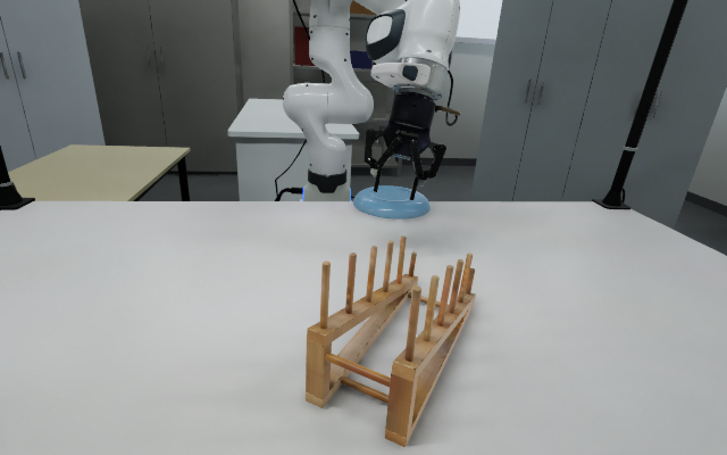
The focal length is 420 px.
[request] For this image, determine the depth of the wooden plate rack at (418, 361). Tell me briefly.
[reply] 0.409 metres or so.
[request] Depth estimate for the blue plate at (397, 204), please. Tell me briefly.
[reply] That's 1.012 metres.
[request] Is the distance from the camera to pixel (327, 347) greater than the distance to pixel (556, 279)? Answer yes or no.
[reply] No.
[request] Out of pixel (339, 87) and pixel (700, 360), which is closer in? Tell me briefly.
[reply] Pixel (700, 360) is closer to the camera.
